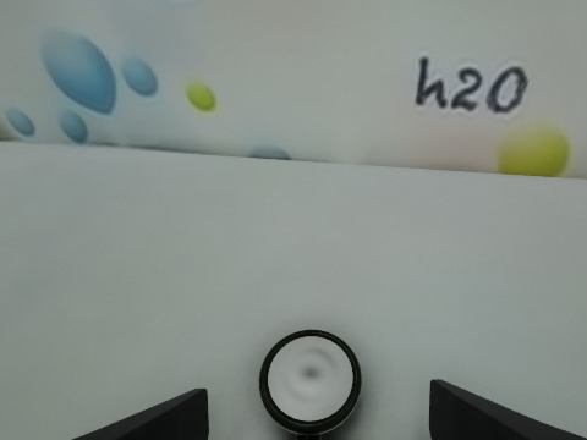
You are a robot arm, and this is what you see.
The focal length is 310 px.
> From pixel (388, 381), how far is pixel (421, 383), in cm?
1.3
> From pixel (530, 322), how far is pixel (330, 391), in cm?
9.9
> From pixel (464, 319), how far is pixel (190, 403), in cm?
11.7
